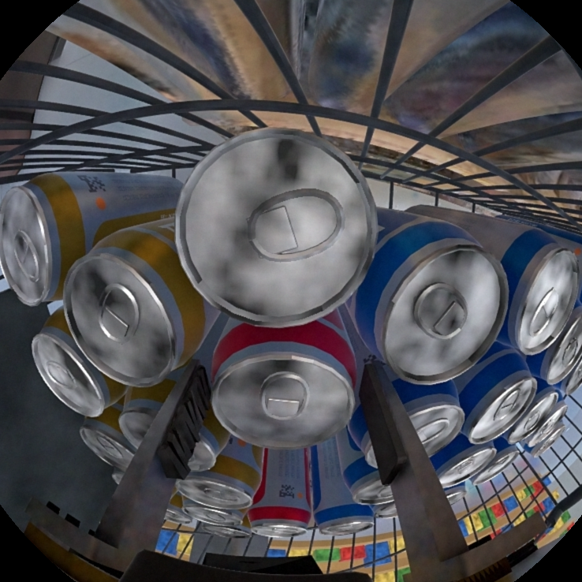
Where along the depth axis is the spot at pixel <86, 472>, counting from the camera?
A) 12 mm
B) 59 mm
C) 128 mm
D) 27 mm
C) 128 mm

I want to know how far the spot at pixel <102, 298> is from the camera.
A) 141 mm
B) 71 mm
B) 71 mm

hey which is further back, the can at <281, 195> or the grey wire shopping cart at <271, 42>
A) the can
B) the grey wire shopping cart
A) the can

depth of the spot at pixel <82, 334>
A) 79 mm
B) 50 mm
A) 79 mm

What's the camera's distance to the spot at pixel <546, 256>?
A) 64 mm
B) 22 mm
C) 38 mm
A) 64 mm

